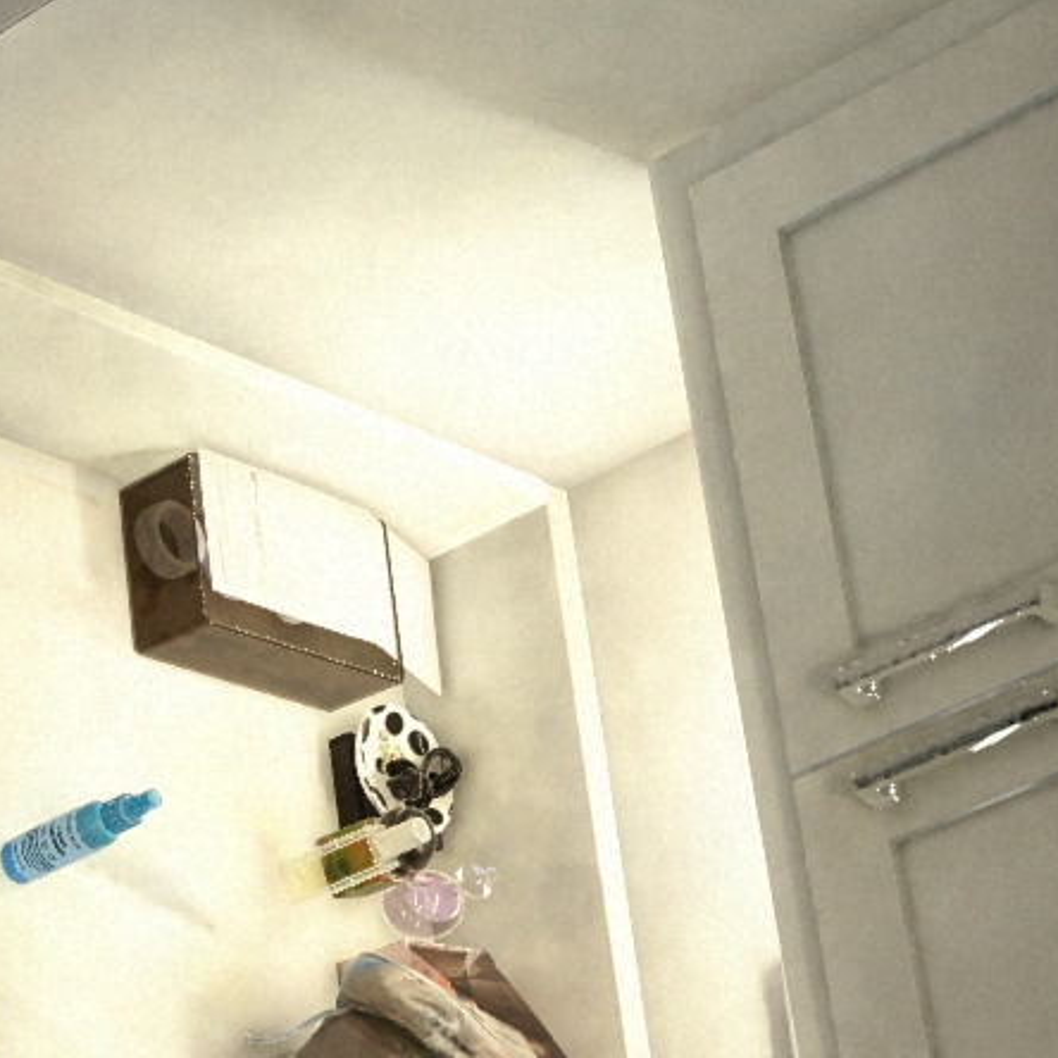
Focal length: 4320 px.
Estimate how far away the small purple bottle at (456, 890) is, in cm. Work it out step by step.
Actual size ≈ 8.4 cm
Edge pixels: (388, 925), (495, 871)
Size in the image = √((495 − 388)² + (925 − 871)²) = 120 px
Distance from the camera = focal length × actual size ÷ size in the image = 4320 × 8.4 ÷ 120 = 302.4 cm
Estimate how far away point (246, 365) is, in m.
2.851
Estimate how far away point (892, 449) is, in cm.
246.9
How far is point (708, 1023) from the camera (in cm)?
286.3
